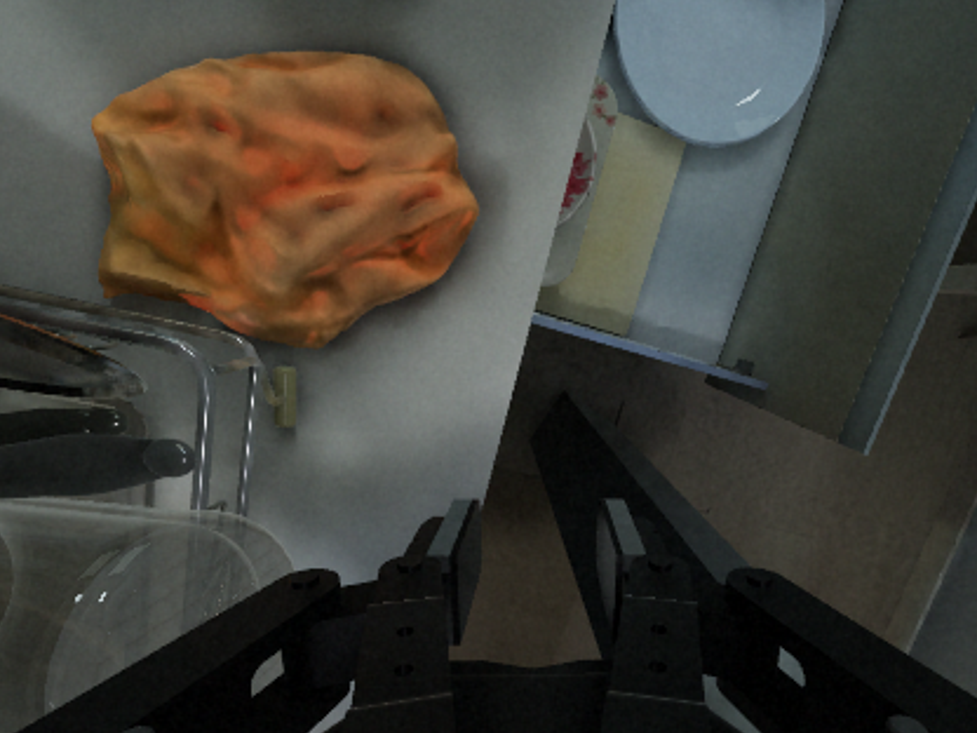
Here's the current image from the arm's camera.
If I wanted my jaws lined up with the wire basket at [64, 327], how far would I slide sideways in cm? Just the number. Count left as positive. 19.1
Must the jaws be moved left so they line up with the pan at [71, 466]? Yes.
How far in front of the tool tip does the pan at [71, 466] sit along the gripper's axis, ignoring sideways offset in cm? Just the number. 4.2
Gripper needs to face the orange cloth at [355, 203]. What's the shift across and up/down in cm? Just the number. Count left and down as positive. [10.1, -11.0]
